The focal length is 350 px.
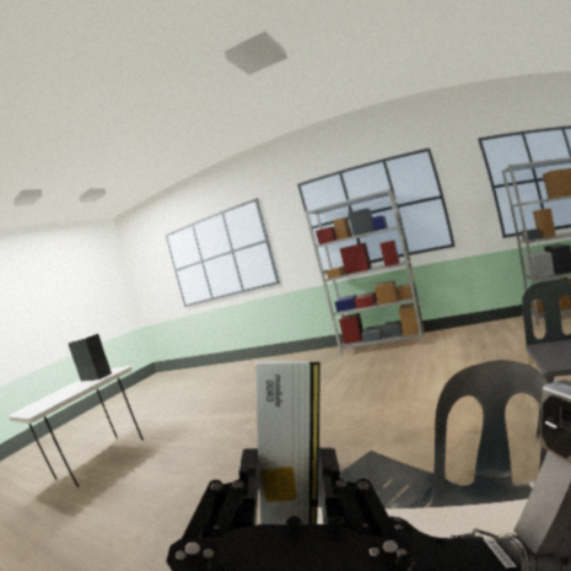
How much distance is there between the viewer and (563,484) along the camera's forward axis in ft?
0.488

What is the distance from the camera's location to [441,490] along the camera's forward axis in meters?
0.925

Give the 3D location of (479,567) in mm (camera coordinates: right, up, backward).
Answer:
(121, -168, -143)

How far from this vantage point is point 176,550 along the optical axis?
0.316ft

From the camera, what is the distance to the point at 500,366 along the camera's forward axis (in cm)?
90.9

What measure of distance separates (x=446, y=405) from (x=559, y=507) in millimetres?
924

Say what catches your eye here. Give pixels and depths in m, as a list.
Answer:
- dark plastic chair (473, 381): 0.960 m

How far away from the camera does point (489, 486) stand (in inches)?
33.50

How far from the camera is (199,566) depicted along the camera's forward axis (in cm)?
9.1

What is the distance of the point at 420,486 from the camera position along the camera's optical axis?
97.7 centimetres

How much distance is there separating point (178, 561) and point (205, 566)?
0.033 ft

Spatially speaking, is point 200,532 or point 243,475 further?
point 243,475

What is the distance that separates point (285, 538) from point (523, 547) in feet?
0.611

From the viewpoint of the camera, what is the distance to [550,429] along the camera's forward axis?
0.555 feet

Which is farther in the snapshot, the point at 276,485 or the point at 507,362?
the point at 507,362

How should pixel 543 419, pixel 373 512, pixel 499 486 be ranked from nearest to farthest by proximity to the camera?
pixel 373 512 < pixel 543 419 < pixel 499 486

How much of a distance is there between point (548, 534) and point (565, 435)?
0.070 metres

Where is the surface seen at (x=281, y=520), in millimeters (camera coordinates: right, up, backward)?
(-2, -122, -156)
